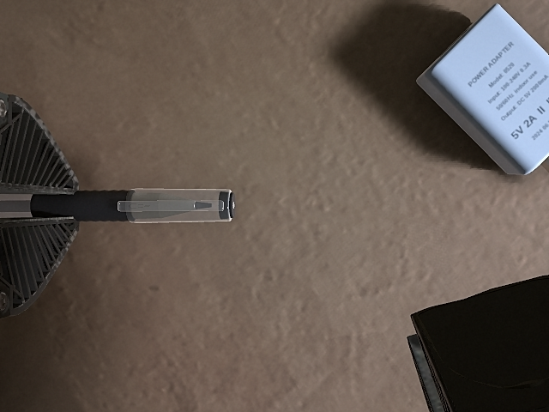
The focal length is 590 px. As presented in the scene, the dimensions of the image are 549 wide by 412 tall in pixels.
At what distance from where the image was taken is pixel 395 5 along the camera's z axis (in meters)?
0.22

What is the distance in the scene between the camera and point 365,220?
0.22 meters

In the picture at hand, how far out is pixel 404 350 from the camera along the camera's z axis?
0.22 m

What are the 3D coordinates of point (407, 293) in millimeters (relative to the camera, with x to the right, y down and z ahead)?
(50, 33, 222)

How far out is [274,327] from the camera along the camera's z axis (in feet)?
0.74

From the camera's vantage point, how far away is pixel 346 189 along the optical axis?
0.22m

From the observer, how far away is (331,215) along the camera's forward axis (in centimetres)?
22.2

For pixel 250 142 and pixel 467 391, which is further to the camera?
pixel 250 142

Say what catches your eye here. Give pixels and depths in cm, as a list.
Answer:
- white wall charger (511, 109): 19.3 cm

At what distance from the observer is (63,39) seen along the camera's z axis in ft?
0.73

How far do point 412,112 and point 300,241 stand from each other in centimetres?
6.3

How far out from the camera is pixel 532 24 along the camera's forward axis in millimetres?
214

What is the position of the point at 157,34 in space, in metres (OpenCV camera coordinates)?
(-0.044, -0.064, 0.221)

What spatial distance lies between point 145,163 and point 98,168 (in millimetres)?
18

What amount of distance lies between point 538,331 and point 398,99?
0.455 ft

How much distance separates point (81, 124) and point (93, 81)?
0.054 feet
